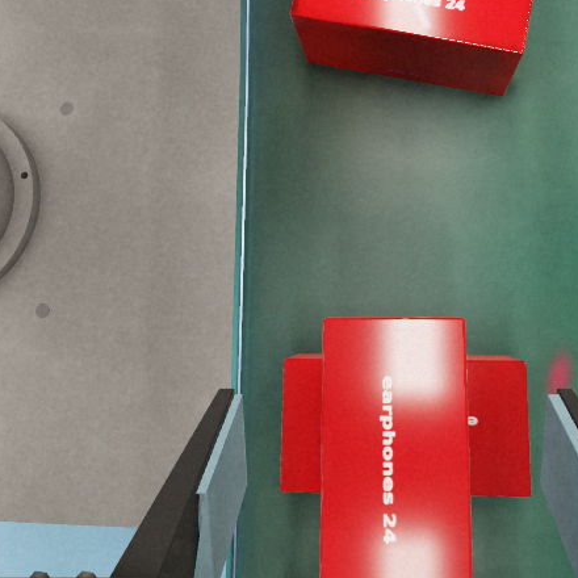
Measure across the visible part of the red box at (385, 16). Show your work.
True size: about 12.1 cm
Edge pixels: (292, 1), (525, 40)
Size in pixels = sqrt((525 - 292)^2 + (40 - 1)^2) = 236 px
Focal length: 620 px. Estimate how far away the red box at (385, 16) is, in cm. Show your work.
Depth = focal length * true size / size in pixels = 620 * 12.1 / 236 = 31.8 cm
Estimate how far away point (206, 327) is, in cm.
54.1
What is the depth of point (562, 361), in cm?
34.7
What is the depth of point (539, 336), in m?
0.35
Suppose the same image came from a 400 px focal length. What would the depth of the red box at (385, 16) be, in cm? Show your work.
Depth = focal length * true size / size in pixels = 400 * 12.1 / 236 = 20.5 cm
